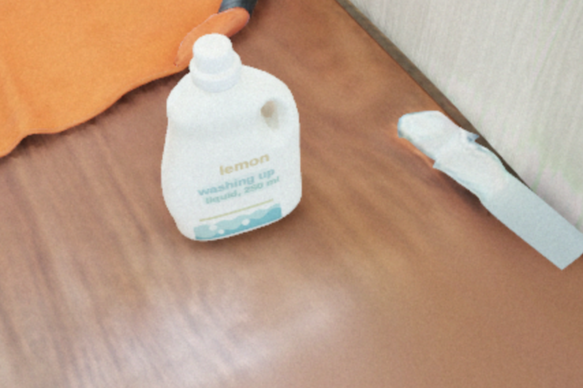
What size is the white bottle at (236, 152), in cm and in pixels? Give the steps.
Actual size ~ 5.4 cm
Endpoints: (162, 155), (298, 150)
Size in the image = sqrt((298 - 162)**2 + (155 - 150)**2) = 136 px
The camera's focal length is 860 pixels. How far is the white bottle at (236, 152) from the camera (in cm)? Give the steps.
Depth = focal length * actual size / size in the image = 860 * 5.4 / 136 = 34.1 cm
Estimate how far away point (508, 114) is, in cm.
37.3
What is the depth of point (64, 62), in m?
0.45
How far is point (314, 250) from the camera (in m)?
0.36
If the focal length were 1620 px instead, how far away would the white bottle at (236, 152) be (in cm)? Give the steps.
Depth = focal length * actual size / size in the image = 1620 * 5.4 / 136 = 64.3 cm
